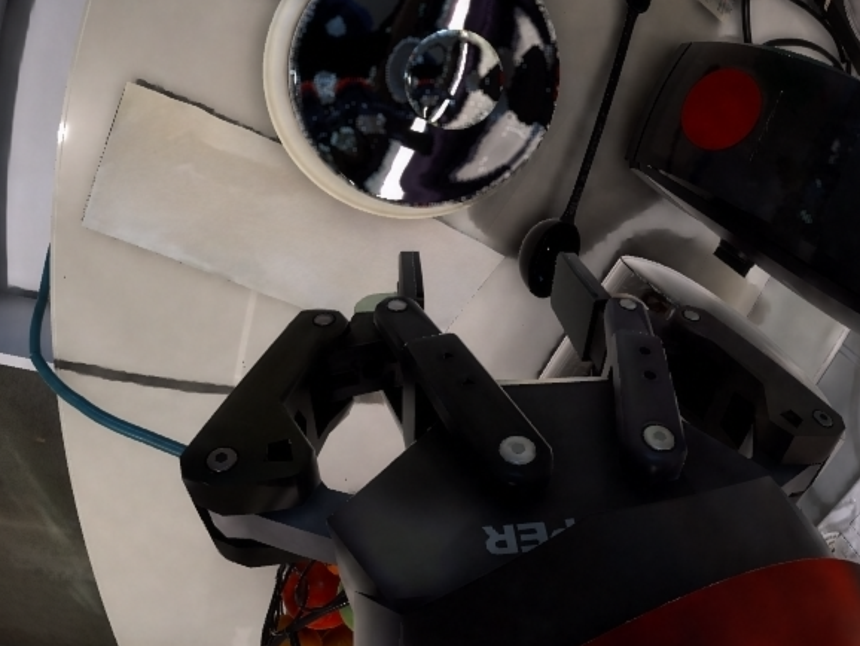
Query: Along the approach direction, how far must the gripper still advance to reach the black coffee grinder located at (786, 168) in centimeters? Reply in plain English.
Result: Estimated 1.9 cm.
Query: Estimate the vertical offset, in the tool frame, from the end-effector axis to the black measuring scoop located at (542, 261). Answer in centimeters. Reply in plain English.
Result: For the arm to point straight at the black measuring scoop located at (542, 261), its up/down shift in the gripper frame is 4.6 cm down.
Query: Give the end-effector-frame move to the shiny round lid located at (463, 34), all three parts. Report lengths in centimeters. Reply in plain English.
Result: Travel 0.6 cm to the left, 8.4 cm up and 4.5 cm forward.
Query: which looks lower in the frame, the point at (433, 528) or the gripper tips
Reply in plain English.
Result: The point at (433, 528) is lower in the frame.
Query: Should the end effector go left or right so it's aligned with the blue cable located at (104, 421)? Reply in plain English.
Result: Left, I think.
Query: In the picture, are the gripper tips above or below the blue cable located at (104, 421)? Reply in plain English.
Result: In the picture, the gripper tips are above the blue cable located at (104, 421).
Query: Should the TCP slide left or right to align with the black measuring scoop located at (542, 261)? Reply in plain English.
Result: That's right.
